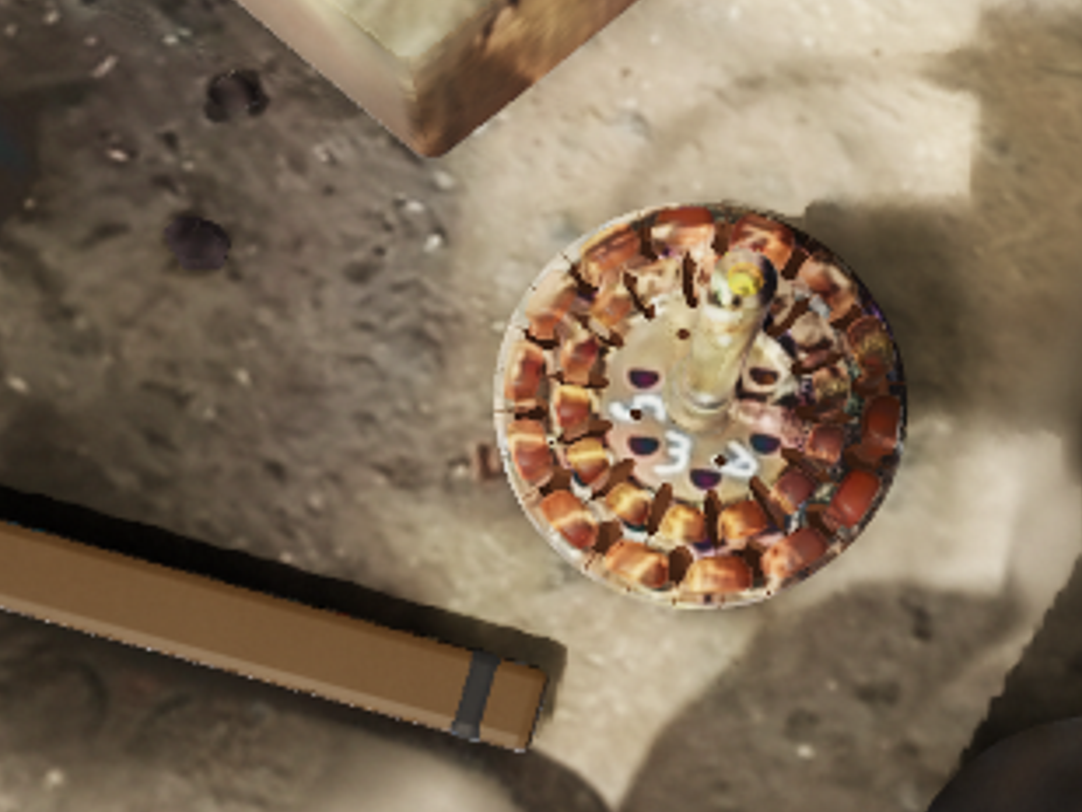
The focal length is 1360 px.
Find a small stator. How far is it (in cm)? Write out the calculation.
Location: (628, 428)
Edges: (493, 406), (906, 406)
Apparent size = 906 - 493 = 413 px
Real size: about 13.1 cm
Distance = focal length * real size / apparent size = 1360 * 13.1 / 413 = 43.1 cm
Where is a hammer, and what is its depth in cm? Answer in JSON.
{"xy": [236, 628], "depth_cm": 41.1}
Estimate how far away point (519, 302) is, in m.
0.44
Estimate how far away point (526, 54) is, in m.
0.45
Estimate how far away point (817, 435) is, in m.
0.43
